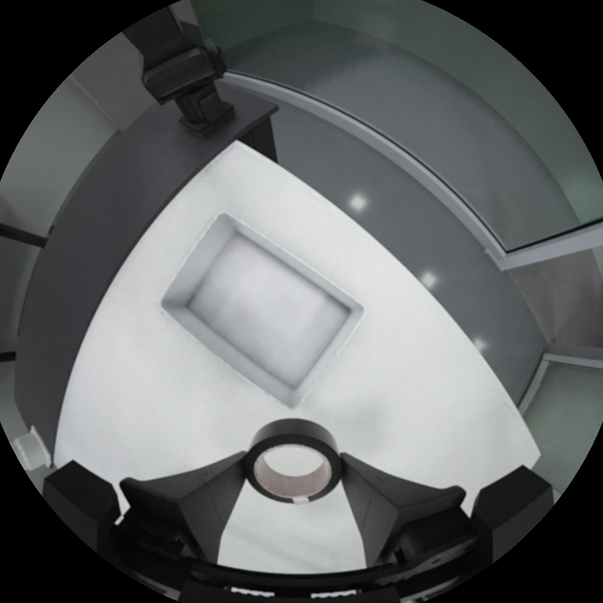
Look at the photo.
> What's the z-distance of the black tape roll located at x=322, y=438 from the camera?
10.0cm.
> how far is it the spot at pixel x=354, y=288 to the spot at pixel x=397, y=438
18.9cm.
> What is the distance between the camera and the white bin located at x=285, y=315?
22.5cm.
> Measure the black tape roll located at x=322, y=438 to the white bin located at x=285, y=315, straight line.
13.9cm.
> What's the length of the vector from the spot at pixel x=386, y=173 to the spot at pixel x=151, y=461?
138.7cm.
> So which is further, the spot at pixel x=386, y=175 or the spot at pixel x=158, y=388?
The spot at pixel x=386, y=175.
